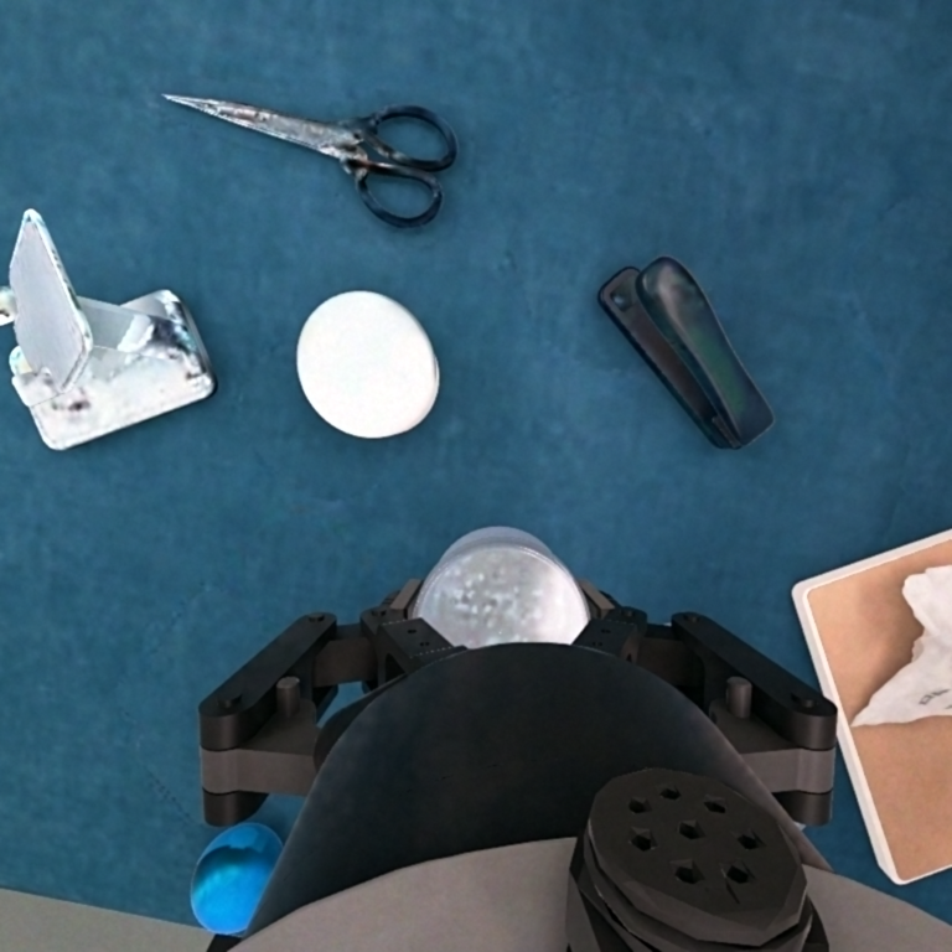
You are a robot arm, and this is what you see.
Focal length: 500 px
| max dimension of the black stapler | 0.122 m |
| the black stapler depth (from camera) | 0.259 m |
